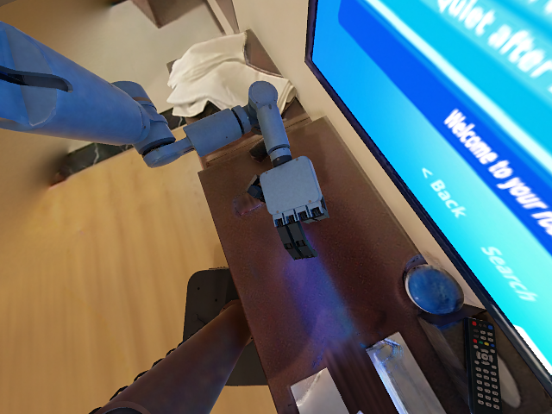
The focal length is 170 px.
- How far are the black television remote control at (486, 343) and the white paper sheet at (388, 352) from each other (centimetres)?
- roughly 18.1 cm
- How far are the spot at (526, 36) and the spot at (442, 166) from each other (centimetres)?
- roughly 10.8 cm
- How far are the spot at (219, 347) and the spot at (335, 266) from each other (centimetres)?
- roughly 38.4 cm
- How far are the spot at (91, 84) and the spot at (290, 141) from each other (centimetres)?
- roughly 50.9 cm
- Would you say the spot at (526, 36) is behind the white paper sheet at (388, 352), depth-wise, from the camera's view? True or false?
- false
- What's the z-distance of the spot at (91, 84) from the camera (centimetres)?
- roughly 18.0 cm
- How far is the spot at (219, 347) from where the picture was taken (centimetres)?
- roughly 46.2 cm
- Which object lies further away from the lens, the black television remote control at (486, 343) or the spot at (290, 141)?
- the spot at (290, 141)
